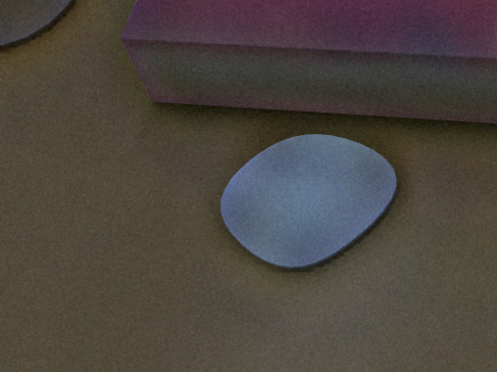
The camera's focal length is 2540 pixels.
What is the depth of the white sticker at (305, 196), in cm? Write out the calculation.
Physical size: about 3.4 cm
Endpoints: (246, 248), (365, 146)
Apparent size = sqrt((365 - 246)^2 + (248 - 146)^2) = 157 px
Distance = focal length * physical size / apparent size = 2540 * 3.4 / 157 = 55.0 cm
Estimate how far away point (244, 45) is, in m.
0.535
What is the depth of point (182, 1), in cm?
54.9
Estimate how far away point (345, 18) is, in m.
0.532
